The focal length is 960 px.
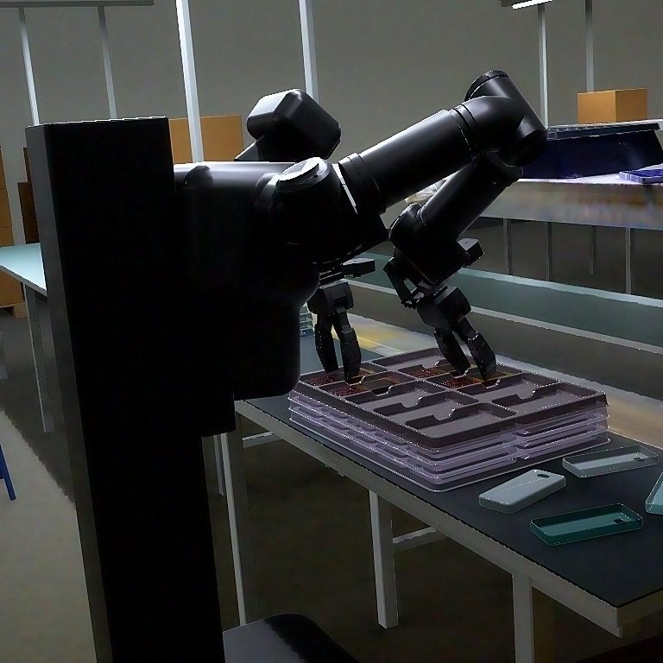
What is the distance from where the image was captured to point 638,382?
6.269ft

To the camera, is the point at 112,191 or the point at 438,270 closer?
the point at 112,191

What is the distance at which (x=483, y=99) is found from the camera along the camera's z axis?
1326mm

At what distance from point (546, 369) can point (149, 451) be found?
952 mm

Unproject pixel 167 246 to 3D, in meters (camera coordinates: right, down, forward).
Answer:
(-0.241, -0.125, 1.413)

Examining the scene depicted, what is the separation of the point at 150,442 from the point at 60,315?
0.754 feet

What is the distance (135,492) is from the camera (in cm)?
144.8

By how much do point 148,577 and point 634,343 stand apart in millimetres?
1278

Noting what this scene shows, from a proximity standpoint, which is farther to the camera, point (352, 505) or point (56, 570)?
point (352, 505)

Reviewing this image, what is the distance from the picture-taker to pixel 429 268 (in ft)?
5.026

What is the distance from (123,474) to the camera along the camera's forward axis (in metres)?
1.434

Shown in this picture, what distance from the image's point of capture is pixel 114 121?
1350mm

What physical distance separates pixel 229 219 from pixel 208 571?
55.9 cm

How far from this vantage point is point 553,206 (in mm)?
1763

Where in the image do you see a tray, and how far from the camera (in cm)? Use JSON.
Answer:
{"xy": [433, 471], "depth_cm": 143.2}

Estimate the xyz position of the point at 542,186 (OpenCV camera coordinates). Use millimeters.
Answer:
(390, -267, 1782)

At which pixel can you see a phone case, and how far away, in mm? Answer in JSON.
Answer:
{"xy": [508, 497], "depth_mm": 1355}

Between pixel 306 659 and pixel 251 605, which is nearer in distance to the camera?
pixel 306 659

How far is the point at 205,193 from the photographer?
138.1 centimetres
